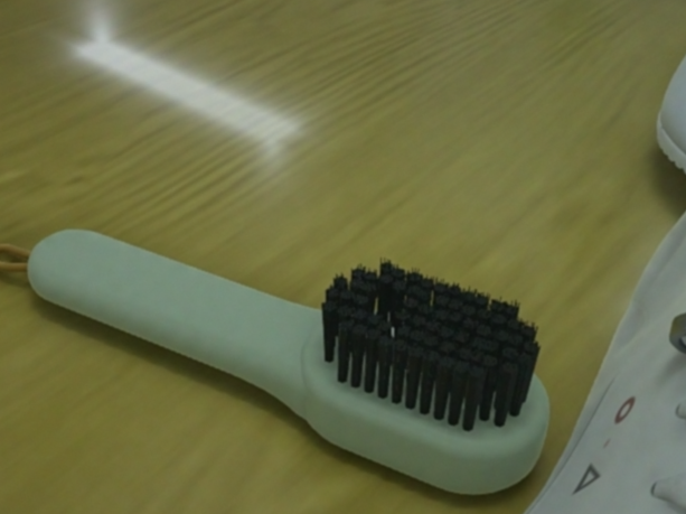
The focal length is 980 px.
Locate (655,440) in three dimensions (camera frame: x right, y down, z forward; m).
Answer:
(0.059, 0.035, 0.187)

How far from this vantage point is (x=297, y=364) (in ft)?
0.85

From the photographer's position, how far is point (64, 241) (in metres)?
0.30

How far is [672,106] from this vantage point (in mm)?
352

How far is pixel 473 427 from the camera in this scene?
24.0 centimetres

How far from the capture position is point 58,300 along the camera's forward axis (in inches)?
11.33

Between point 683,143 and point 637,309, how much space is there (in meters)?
0.10

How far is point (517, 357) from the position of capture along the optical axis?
0.767ft

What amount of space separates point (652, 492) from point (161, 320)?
5.68 inches

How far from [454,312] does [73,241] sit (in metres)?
0.12

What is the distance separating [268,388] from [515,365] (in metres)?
0.07

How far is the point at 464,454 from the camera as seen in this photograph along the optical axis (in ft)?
0.78

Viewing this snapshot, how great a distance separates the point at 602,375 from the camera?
240 mm

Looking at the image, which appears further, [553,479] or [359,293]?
[359,293]

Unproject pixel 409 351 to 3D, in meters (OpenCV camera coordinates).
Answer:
(0.016, 0.022, 0.233)

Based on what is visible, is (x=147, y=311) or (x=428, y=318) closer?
(x=428, y=318)

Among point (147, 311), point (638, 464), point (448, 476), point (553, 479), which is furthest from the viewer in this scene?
point (147, 311)
